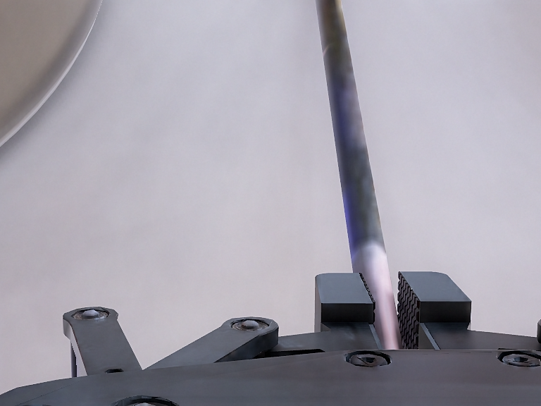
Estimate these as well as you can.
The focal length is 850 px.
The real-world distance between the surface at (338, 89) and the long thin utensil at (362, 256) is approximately 0.059 metres.
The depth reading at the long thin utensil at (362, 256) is 0.149 metres.
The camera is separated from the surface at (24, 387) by 0.082 metres.
